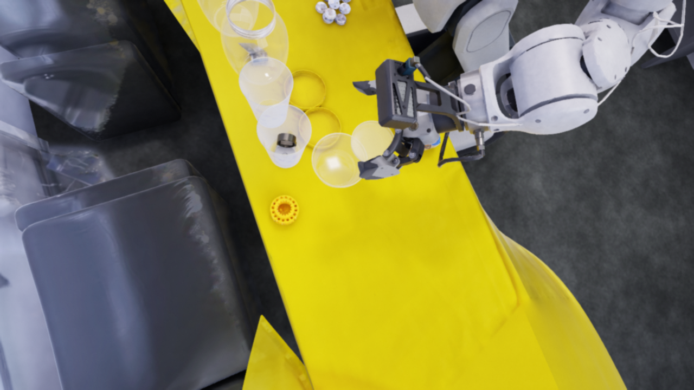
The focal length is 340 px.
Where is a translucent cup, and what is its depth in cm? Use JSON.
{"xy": [265, 92], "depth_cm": 65.4}
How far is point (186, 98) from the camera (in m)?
1.434
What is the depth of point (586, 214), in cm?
165.6
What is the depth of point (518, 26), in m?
1.797
